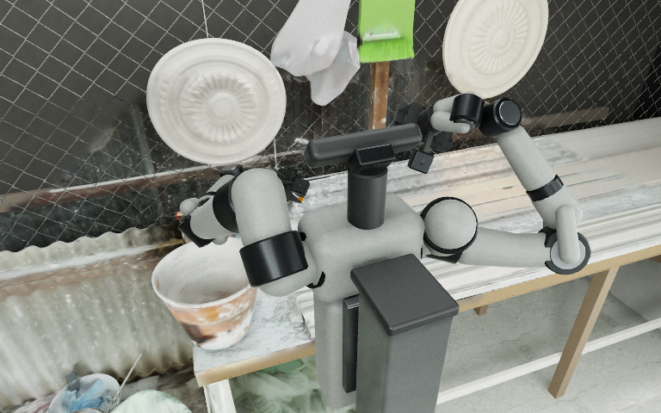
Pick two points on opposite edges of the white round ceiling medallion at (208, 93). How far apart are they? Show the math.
True span ≈ 41.6 cm
Edge pixels: (164, 54), (267, 146)
Span in pixels = √((267 - 164)² + (146 - 54)²) = 138 px
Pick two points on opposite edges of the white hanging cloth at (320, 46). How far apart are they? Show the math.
True span ≈ 25.0 cm
Edge pixels: (299, 76), (349, 6)
Span in pixels = √((349 - 299)² + (76 - 6)²) = 86 px
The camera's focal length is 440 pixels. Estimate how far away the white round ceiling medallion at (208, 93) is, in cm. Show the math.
Depth = focal length × true span / span in pixels = 440 × 41.6 / 138 = 132.6 cm
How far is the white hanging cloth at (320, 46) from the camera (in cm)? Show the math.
Depth = focal length × true span / span in pixels = 440 × 25.0 / 86 = 127.9 cm
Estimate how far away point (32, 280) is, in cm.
146.2
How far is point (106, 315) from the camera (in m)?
1.697
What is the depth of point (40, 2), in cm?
130.8
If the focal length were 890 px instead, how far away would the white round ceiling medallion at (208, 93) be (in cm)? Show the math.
Depth = focal length × true span / span in pixels = 890 × 41.6 / 138 = 268.3 cm
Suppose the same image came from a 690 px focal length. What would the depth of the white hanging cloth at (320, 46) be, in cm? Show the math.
Depth = focal length × true span / span in pixels = 690 × 25.0 / 86 = 200.6 cm
